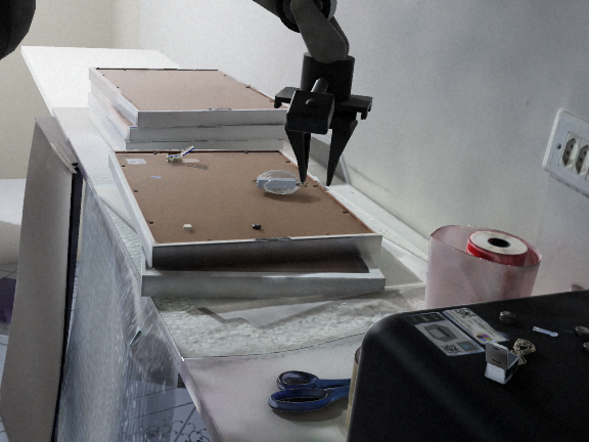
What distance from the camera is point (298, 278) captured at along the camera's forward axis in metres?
0.95

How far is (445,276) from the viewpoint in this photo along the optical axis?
2.954 feet

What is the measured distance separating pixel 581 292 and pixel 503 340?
14.0 centimetres

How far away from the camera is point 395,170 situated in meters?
1.27

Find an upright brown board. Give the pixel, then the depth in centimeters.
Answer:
(36, 342), 167.1 centimeters

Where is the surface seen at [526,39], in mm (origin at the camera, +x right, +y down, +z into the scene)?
(299, -235, 966)

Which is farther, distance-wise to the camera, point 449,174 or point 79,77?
point 79,77

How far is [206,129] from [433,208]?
472 millimetres

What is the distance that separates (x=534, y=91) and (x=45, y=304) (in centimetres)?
112.2

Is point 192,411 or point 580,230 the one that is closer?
point 580,230

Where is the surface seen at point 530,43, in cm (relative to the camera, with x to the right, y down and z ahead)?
(30.3, -22.8, 95.9)

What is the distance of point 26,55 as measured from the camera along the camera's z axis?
237.4 centimetres

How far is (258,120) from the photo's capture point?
4.743ft

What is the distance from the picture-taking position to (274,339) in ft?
2.80

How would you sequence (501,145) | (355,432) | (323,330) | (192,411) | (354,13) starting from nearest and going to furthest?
(355,432)
(323,330)
(501,145)
(354,13)
(192,411)

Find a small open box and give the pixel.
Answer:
(501,358)

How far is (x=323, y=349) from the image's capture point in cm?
84.9

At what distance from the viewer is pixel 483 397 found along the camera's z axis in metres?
0.49

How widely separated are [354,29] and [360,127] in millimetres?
182
